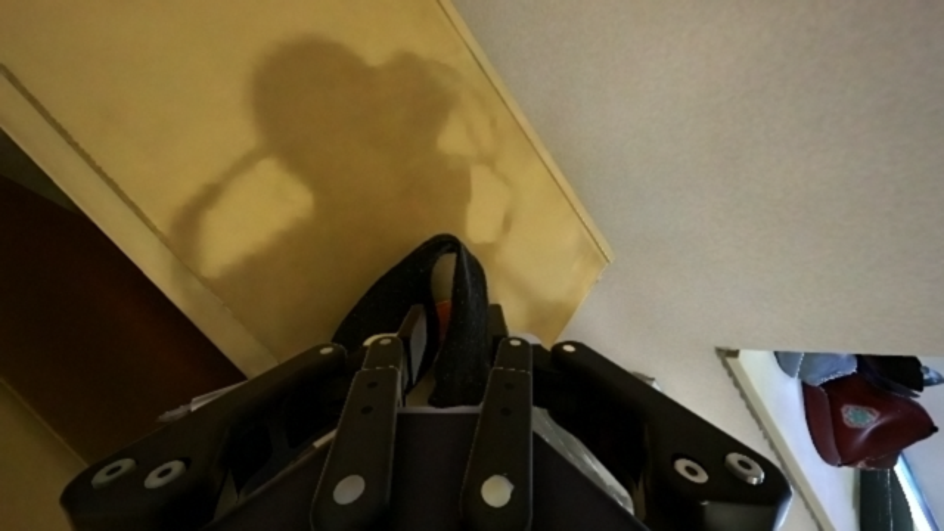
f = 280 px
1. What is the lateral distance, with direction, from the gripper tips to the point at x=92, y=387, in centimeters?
27.8 cm left
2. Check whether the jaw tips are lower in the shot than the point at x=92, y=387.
nope
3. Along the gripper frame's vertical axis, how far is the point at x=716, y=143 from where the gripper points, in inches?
5.0 in up
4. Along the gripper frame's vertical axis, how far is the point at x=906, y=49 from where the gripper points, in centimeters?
18.1 cm up
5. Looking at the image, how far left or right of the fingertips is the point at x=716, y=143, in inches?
11.9 in right
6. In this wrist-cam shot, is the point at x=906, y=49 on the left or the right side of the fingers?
right
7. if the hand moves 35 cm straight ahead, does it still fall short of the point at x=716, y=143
nope
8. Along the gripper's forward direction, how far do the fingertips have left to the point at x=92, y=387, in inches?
around 1.8 in
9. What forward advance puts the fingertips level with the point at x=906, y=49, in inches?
around 5.0 in
